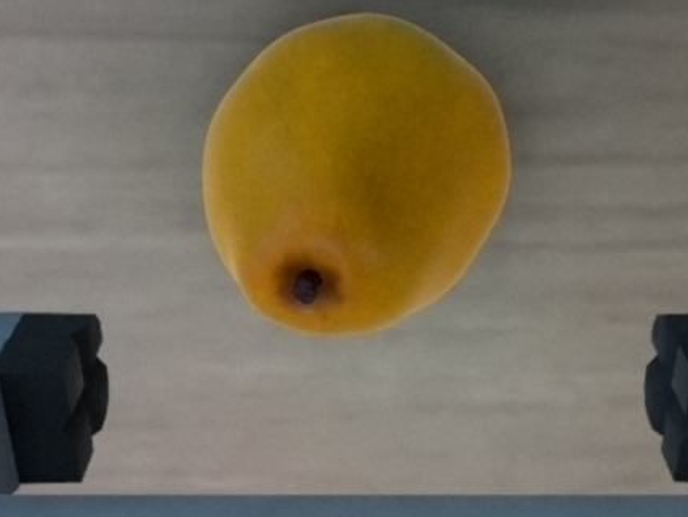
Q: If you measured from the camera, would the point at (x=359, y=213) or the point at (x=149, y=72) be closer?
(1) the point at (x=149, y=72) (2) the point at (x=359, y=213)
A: (2) the point at (x=359, y=213)
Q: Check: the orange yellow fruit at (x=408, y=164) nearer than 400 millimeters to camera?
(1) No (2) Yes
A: (2) Yes
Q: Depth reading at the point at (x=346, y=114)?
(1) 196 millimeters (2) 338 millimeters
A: (1) 196 millimeters
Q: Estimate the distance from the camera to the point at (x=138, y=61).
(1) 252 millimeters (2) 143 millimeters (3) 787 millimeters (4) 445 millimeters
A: (1) 252 millimeters
